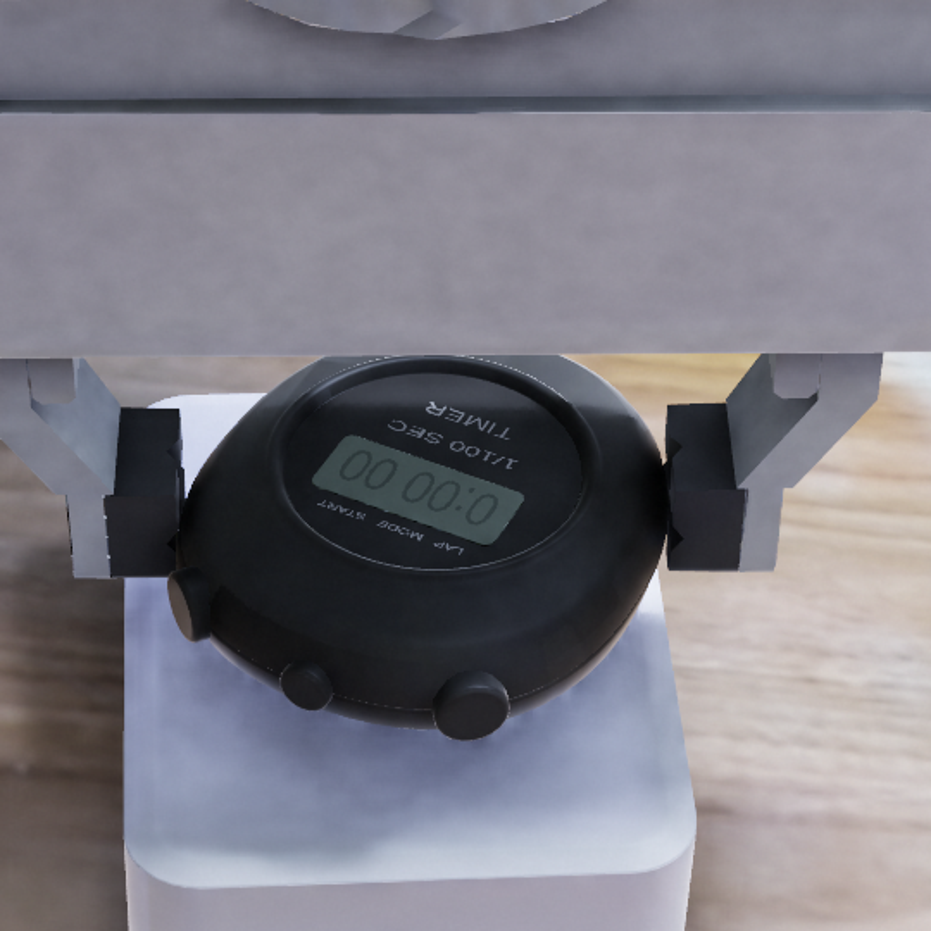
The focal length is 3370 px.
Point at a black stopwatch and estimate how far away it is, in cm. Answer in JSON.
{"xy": [495, 524], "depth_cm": 44.5}
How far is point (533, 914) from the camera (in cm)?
45.1
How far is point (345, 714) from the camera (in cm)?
43.6
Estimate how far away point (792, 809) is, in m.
0.493
